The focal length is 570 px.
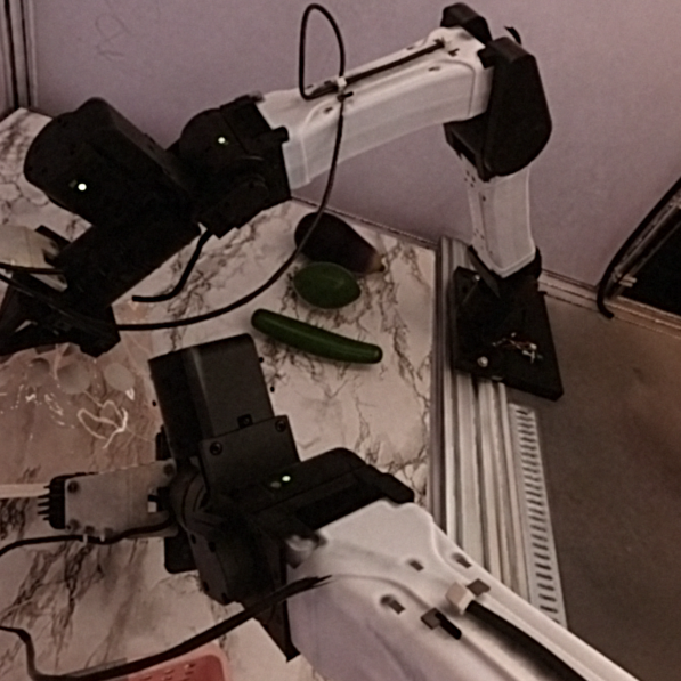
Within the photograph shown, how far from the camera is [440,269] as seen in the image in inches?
37.02

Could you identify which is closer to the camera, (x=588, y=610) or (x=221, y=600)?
(x=221, y=600)

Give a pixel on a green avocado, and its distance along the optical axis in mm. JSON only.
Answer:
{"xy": [324, 288], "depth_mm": 736}

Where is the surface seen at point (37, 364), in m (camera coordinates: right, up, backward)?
(-0.252, -0.020, -0.464)

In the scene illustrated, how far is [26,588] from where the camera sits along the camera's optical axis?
0.46m

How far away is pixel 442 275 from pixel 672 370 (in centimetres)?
39.7

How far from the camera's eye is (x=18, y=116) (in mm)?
856

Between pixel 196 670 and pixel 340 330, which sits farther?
pixel 340 330

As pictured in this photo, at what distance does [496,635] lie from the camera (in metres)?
0.18

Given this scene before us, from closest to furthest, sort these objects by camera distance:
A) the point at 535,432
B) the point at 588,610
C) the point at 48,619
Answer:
the point at 48,619
the point at 588,610
the point at 535,432

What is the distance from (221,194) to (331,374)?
349 millimetres

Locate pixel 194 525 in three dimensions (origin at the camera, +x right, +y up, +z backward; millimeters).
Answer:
(-67, -85, -263)

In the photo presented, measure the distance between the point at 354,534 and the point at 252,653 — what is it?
32.4 centimetres

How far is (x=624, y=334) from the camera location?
38.24 inches

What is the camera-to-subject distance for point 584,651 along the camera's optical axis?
0.580ft

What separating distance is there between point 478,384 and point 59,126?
0.59m

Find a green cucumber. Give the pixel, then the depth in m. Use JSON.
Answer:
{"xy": [274, 324], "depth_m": 0.688}

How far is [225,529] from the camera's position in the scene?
0.24 m

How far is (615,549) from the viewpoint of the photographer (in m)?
0.67
